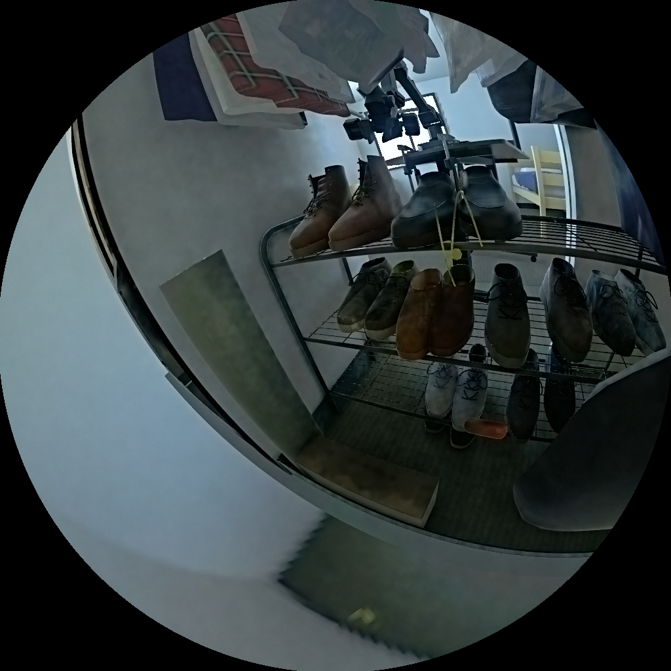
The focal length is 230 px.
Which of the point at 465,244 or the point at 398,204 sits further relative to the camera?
the point at 398,204

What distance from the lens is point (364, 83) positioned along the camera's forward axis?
27.6 centimetres

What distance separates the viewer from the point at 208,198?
35.8 centimetres

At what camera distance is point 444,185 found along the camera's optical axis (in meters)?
0.307

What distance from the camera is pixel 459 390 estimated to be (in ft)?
1.679

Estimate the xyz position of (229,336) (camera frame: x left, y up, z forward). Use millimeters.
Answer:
(150, -1, 306)

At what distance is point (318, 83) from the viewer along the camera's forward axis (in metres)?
0.219

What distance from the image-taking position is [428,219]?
0.858 feet

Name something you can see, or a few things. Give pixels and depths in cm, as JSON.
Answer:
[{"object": "brown shoe", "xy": [415, 301], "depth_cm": 46.1}, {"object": "brown boot", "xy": [368, 213], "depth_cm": 36.3}, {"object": "grey lace-up shoe", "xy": [501, 321], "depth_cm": 33.2}]

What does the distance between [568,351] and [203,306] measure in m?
0.576

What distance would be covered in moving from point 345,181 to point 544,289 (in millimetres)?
554

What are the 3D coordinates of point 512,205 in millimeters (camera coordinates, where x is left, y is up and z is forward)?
(-250, 184, 225)

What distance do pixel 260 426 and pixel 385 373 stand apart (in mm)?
569

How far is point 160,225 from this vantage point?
298 millimetres

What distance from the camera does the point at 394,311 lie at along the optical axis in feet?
1.596

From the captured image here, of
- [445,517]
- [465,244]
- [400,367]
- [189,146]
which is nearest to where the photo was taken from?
[465,244]

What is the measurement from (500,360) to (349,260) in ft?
1.899

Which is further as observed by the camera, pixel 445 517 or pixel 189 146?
pixel 445 517
